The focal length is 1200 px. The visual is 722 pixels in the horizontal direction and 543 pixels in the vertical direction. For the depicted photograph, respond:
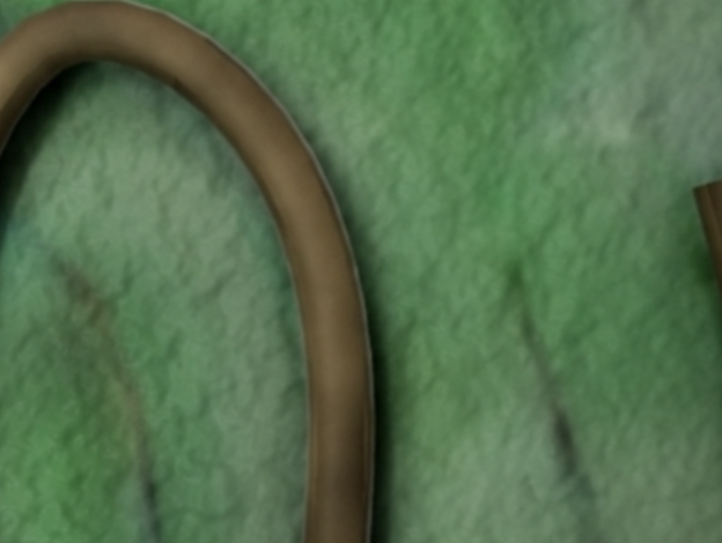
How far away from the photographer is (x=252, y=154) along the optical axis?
0.316ft

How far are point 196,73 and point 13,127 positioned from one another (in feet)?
0.056

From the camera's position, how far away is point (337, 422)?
0.095 m

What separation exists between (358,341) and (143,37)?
0.098ft

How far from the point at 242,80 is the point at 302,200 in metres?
0.011

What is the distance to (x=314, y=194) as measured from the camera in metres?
0.096

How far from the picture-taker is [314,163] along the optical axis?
0.097 meters

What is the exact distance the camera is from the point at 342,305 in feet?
0.313

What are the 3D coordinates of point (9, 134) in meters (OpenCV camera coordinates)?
(-0.029, -0.011, 0.101)

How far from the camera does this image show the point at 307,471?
0.097m

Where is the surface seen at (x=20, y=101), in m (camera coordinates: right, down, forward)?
(-0.028, -0.014, 0.098)

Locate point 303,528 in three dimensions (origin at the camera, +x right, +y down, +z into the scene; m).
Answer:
(-0.005, 0.021, 0.097)

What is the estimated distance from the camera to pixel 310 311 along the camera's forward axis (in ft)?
0.314

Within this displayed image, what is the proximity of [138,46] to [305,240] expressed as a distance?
2.1cm

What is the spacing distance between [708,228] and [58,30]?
0.180 ft

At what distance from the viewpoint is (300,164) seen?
96mm

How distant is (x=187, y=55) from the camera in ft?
0.315
